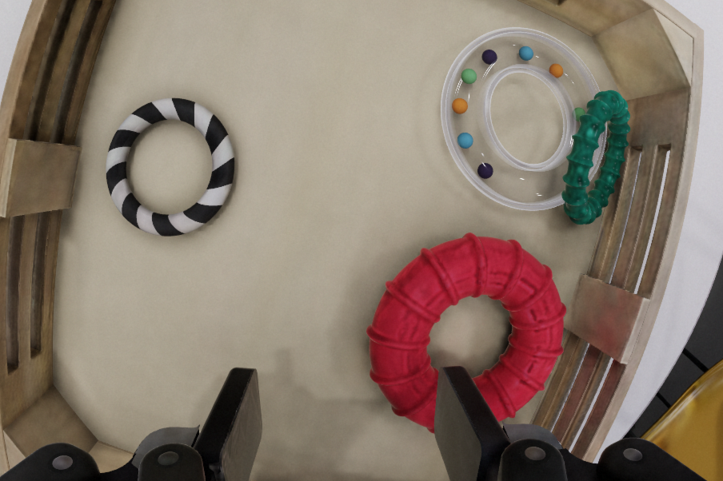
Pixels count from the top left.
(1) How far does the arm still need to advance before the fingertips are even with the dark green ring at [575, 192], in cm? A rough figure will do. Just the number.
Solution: 5
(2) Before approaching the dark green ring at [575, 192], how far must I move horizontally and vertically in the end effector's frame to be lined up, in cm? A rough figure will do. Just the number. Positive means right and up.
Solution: [9, 6]
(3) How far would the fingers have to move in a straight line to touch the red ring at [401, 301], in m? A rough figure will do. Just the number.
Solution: 0.06
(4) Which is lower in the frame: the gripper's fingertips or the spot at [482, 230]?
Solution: the gripper's fingertips
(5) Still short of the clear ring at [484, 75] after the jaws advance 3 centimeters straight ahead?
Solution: yes
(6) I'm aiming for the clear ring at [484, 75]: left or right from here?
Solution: right
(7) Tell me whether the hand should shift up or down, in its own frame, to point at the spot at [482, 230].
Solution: up
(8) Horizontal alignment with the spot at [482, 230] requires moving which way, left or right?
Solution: right
